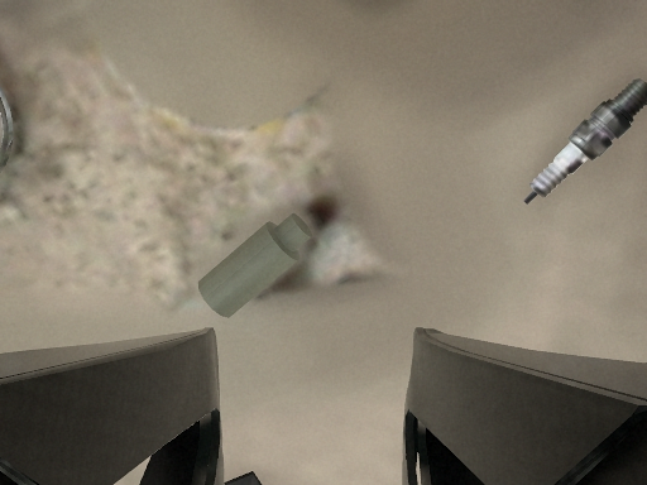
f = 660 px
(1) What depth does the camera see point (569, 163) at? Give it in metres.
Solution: Roughly 0.322 m
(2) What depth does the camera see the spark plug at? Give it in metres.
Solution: Roughly 0.316 m
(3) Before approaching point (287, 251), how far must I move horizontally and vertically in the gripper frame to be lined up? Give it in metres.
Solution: Left 0.016 m; down 0.057 m
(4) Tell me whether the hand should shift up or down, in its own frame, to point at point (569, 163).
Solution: Down
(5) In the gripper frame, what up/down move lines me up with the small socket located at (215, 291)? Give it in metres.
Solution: Down 0.078 m
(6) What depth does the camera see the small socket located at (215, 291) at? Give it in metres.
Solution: Roughly 0.336 m
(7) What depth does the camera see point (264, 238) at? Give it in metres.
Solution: Roughly 0.329 m
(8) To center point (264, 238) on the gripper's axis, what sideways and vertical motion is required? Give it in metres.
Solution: Left 0.028 m; down 0.050 m
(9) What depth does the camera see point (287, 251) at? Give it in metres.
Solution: Roughly 0.330 m
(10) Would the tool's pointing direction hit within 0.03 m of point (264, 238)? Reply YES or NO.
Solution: NO
